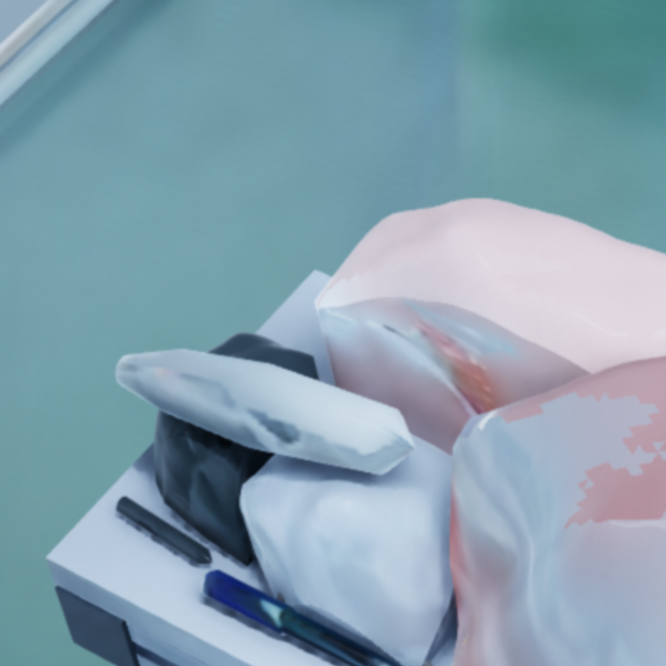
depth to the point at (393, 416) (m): 1.4
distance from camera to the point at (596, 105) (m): 2.2
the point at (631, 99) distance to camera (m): 2.2
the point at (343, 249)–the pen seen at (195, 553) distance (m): 0.7
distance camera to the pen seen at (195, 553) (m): 1.5
